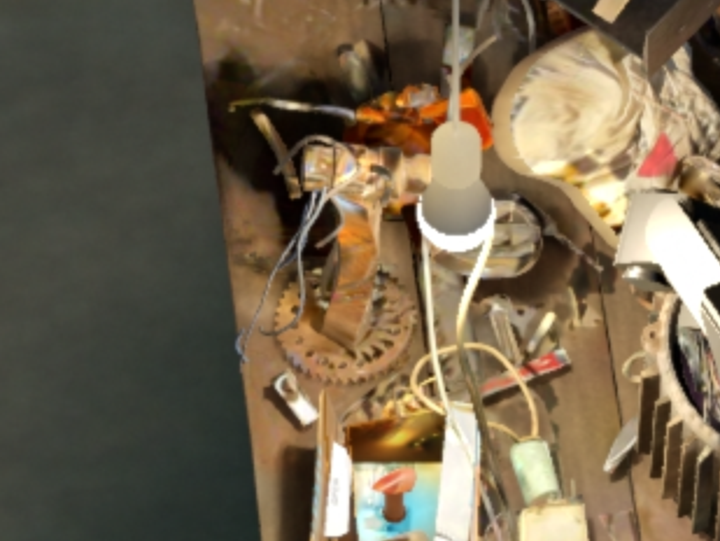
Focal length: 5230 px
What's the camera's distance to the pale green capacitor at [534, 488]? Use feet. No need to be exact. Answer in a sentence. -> The range from the camera to the pale green capacitor at [534, 488] is 14 feet.
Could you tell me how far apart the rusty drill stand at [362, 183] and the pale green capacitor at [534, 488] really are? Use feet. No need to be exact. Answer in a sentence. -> Measured point to point, the rusty drill stand at [362, 183] and the pale green capacitor at [534, 488] are 1 foot apart.
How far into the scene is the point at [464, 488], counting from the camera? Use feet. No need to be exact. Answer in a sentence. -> From the viewpoint of this photo, the point at [464, 488] is 14 feet away.
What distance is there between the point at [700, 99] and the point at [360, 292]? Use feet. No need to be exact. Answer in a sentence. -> The vector from the point at [700, 99] to the point at [360, 292] has a length of 1 foot.
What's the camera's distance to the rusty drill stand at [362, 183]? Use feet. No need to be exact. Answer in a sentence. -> The distance from the camera to the rusty drill stand at [362, 183] is 14 feet.
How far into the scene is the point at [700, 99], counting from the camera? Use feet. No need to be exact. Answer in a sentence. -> From the viewpoint of this photo, the point at [700, 99] is 15 feet away.
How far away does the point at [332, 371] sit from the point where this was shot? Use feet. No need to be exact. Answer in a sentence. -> The picture puts the point at [332, 371] at a depth of 15 feet.
